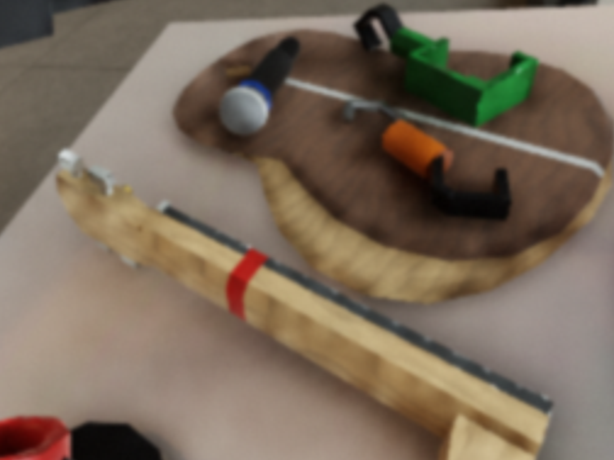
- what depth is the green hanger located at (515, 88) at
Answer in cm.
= 21.0
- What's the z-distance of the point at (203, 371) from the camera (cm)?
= 15.4
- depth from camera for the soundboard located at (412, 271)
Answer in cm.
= 16.9
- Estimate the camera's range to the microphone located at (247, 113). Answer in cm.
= 20.4
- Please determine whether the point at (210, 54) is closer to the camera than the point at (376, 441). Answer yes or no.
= no
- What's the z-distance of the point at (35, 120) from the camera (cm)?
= 160.4
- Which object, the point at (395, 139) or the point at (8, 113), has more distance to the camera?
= point at (8, 113)
